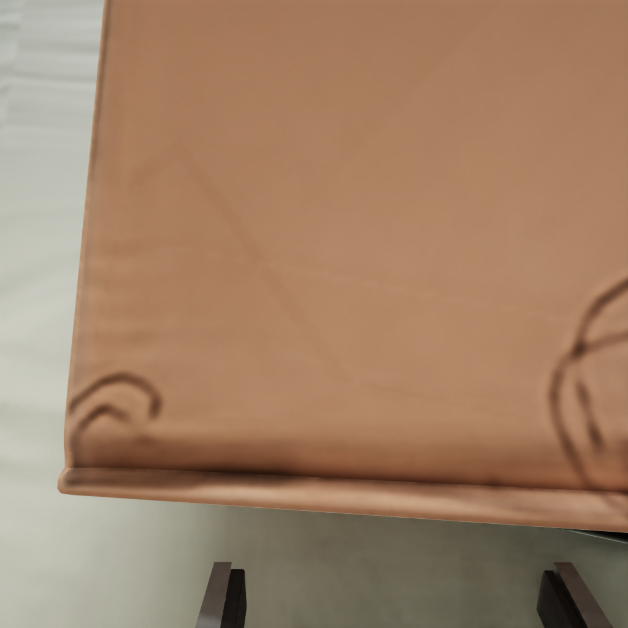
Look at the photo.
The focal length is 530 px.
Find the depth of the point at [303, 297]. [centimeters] 10.7 cm
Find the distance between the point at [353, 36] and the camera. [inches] 4.5 in
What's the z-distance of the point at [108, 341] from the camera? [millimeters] 117 mm
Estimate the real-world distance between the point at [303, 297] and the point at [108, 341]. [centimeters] 4.5 cm
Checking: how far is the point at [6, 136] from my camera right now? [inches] 11.1 in
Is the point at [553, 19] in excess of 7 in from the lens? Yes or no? No
